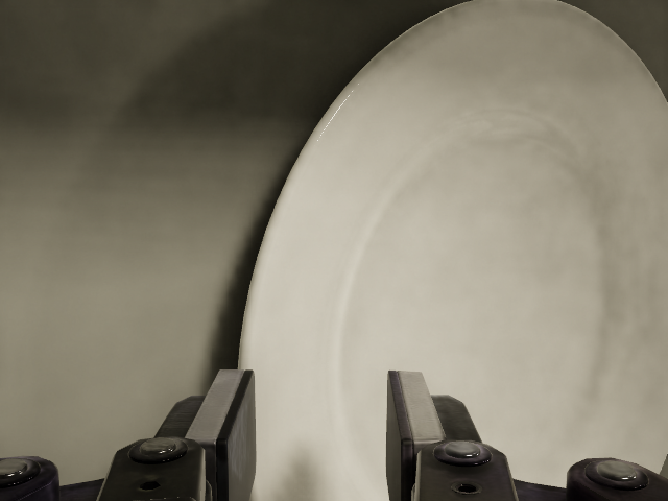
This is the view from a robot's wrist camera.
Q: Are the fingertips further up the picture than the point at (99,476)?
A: yes
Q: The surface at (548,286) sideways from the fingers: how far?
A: 7.1 centimetres to the right
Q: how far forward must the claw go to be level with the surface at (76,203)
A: 1.1 centimetres
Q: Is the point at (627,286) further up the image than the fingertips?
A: yes
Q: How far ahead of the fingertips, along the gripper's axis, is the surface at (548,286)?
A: 9.4 centimetres
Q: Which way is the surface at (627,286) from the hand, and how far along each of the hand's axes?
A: 10.3 centimetres to the right, 0.5 centimetres up and 11.1 centimetres forward
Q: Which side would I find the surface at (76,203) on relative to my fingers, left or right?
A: left
